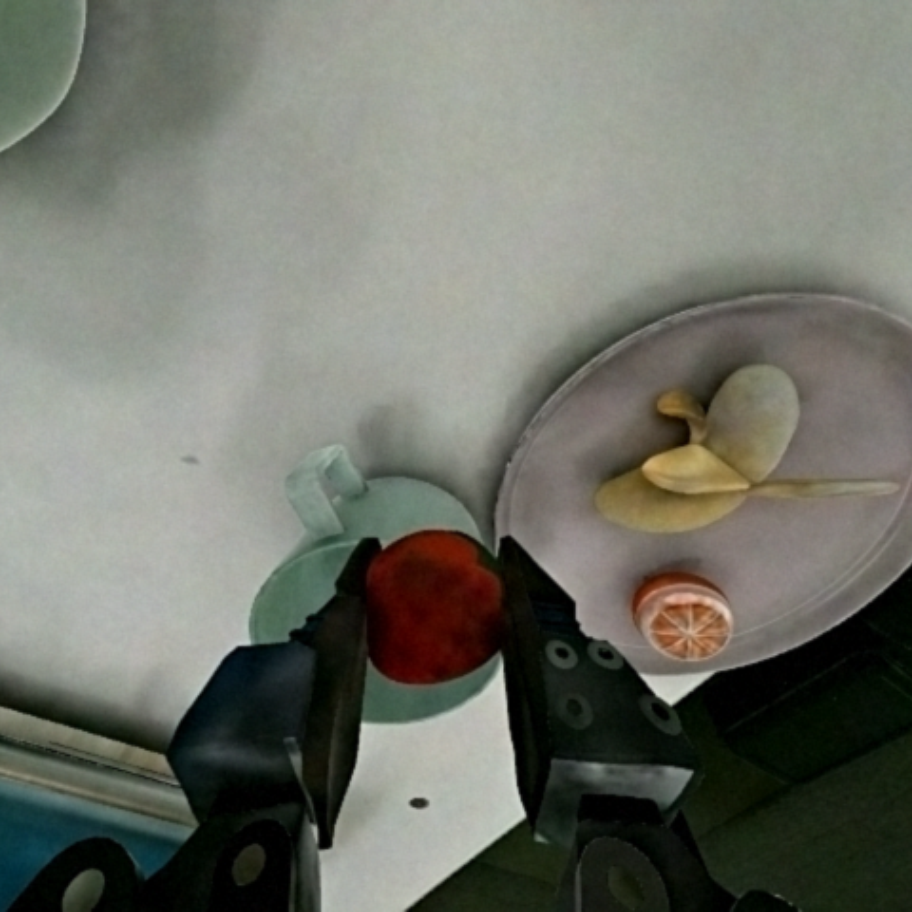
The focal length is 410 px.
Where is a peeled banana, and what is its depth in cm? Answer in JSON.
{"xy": [743, 407], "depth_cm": 20.1}
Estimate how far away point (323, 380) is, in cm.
23.0
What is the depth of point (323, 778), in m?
0.067
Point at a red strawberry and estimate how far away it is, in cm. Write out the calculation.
Pixel: (413, 584)
Endpoints: (436, 530), (436, 683)
Size in pixels = 683 - 530 = 153 px
True size ≈ 3.7 cm
Distance = focal length × true size / size in pixels = 410 × 3.7 / 153 = 9.9 cm
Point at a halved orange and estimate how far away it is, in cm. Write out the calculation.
Pixel: (665, 614)
Endpoints: (651, 646), (714, 584)
Size in pixels = √((714 - 651)² + (646 - 584)²) = 88 px
True size ≈ 5.6 cm
Distance = focal length × true size / size in pixels = 410 × 5.6 / 88 = 26.1 cm
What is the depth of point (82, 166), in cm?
18.7
